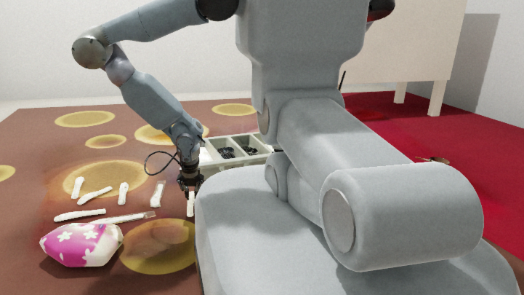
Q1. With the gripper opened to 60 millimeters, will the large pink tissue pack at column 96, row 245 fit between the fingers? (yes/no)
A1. no

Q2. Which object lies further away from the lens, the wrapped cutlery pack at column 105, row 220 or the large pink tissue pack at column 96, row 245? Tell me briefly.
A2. I think the wrapped cutlery pack.

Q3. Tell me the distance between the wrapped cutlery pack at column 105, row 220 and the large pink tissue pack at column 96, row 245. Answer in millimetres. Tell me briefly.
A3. ~206 millimeters

